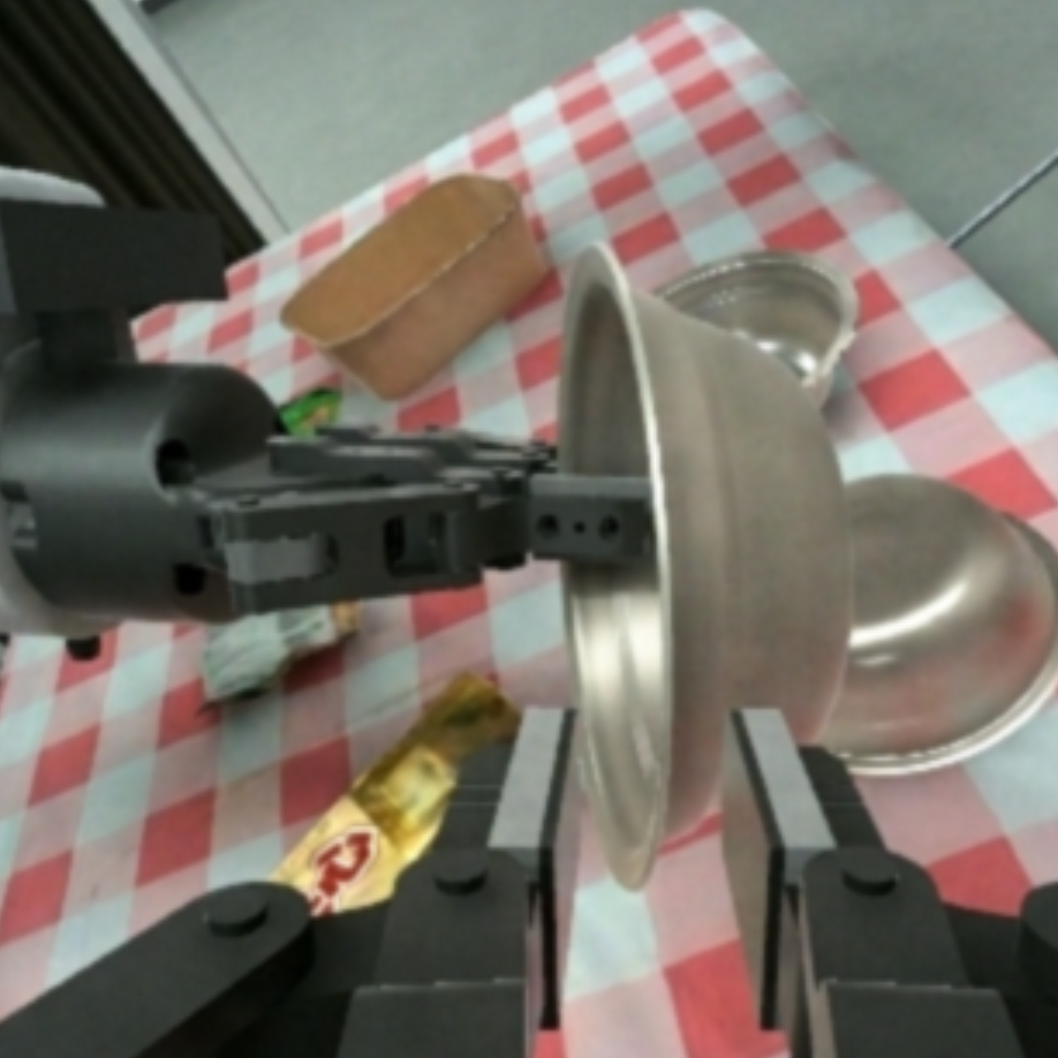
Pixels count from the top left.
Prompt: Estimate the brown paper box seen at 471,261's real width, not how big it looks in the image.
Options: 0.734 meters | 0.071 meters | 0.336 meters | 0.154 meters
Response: 0.154 meters

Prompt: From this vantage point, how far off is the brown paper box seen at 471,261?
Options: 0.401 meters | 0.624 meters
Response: 0.624 meters

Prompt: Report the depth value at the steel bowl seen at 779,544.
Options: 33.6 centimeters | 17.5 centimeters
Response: 17.5 centimeters

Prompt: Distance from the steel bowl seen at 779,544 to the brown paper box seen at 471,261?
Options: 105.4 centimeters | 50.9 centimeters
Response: 50.9 centimeters

